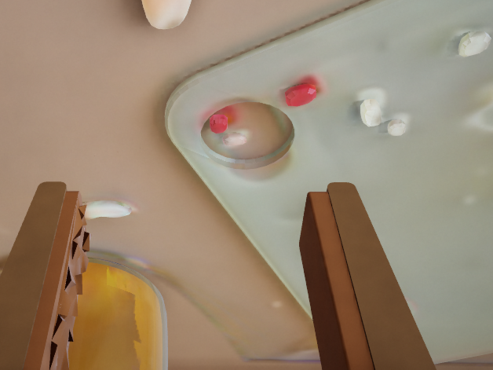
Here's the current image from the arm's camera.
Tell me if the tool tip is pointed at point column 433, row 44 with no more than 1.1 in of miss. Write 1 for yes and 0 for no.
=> 0
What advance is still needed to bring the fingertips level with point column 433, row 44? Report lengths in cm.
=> 8.6 cm
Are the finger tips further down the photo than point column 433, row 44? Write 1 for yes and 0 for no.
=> 1
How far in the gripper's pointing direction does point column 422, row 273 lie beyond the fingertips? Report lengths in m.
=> 0.103 m
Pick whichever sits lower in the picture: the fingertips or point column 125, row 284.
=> point column 125, row 284
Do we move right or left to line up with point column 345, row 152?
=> right
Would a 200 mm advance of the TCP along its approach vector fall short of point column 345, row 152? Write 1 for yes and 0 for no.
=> 0
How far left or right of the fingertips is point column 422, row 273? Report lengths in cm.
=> 10.0 cm to the right
